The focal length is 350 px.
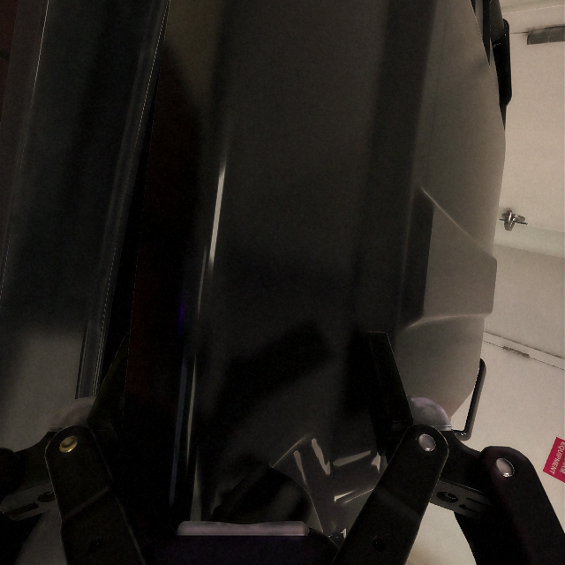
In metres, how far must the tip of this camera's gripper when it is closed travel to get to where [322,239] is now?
0.05

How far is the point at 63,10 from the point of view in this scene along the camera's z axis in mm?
126

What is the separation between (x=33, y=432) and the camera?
163 millimetres

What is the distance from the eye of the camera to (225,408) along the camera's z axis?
102 mm

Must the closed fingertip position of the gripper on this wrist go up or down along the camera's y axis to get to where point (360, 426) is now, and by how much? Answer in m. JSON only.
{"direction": "down", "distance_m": 0.043}

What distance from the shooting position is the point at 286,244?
11.4 cm

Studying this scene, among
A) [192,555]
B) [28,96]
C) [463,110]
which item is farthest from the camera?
[463,110]

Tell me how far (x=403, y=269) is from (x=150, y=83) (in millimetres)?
131

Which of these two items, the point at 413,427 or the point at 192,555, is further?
the point at 413,427

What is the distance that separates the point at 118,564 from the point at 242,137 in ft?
0.34

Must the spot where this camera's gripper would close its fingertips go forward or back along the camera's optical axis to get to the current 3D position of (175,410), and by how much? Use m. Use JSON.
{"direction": "back", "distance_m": 0.048}

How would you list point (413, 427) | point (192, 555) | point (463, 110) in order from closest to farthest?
point (192, 555) → point (413, 427) → point (463, 110)

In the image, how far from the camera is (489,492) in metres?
0.09

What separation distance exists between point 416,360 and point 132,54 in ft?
0.61

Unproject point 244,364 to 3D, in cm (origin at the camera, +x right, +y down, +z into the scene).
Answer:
(-1.1, 2.5, 10.6)

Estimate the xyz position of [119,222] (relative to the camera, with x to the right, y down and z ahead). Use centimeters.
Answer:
(-7.0, -2.6, 15.2)

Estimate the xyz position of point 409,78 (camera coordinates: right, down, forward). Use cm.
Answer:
(5.3, -8.6, 14.8)

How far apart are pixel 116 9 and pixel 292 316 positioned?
0.453 ft

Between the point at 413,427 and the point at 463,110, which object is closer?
the point at 413,427

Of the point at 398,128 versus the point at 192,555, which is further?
the point at 398,128

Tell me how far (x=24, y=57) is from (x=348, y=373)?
17.4cm

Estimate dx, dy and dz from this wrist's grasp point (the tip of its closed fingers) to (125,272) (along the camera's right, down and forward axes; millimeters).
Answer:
(-327, -40, 605)

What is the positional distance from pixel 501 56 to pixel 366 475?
474mm

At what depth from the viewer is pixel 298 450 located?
136 millimetres

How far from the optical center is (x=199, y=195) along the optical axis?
97mm

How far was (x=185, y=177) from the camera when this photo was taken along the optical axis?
99 mm

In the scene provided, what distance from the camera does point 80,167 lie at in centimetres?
14.5
